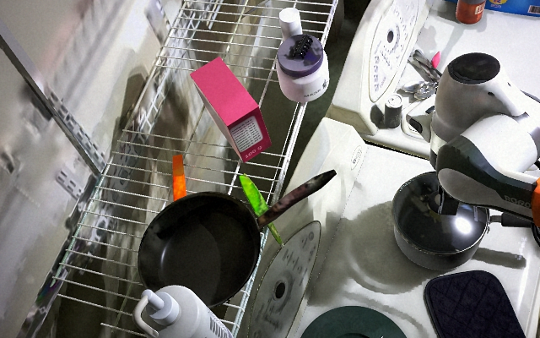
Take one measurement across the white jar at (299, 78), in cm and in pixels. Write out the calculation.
True size ~ 9.6 cm
Endpoints: (279, 83), (329, 73)
Size in the image = sqrt((329 - 279)**2 + (83 - 73)**2) = 51 px
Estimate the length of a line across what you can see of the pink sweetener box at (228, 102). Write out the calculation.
True size ~ 18.9 cm
Endpoints: (202, 66), (263, 151)
Size in the image = sqrt((263 - 202)**2 + (151 - 66)**2) = 105 px
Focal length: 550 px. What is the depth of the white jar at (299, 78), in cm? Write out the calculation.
Distance = focal length * true size / size in the image = 550 * 9.6 / 51 = 103.5 cm
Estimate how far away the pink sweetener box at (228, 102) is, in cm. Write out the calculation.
Distance = focal length * true size / size in the image = 550 * 18.9 / 105 = 99.0 cm
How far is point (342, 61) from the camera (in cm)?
262.2
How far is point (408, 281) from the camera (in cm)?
116.9
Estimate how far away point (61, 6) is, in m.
0.89
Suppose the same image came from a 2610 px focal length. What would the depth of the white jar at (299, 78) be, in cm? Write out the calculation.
Distance = focal length * true size / size in the image = 2610 * 9.6 / 51 = 491.3 cm
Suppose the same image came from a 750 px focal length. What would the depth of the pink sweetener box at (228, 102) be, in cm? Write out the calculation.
Distance = focal length * true size / size in the image = 750 * 18.9 / 105 = 135.0 cm
